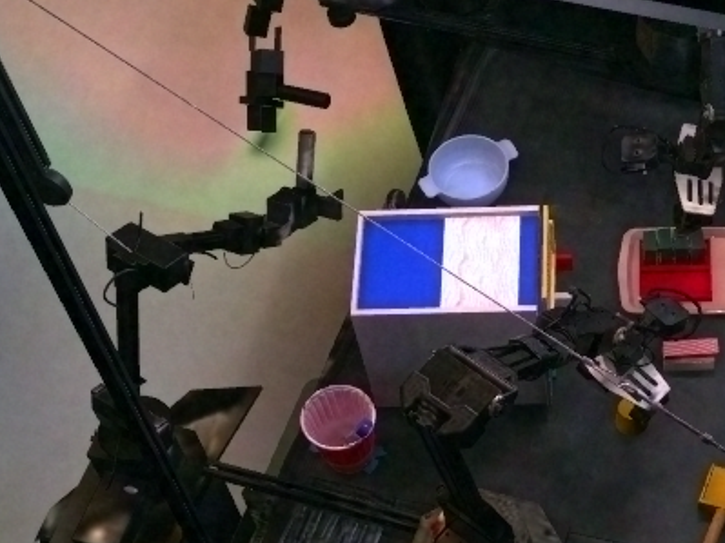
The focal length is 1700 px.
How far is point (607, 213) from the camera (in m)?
2.533
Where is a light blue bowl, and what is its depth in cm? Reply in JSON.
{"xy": [458, 175], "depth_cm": 258.8}
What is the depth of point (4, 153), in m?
1.453
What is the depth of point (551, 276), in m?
2.289
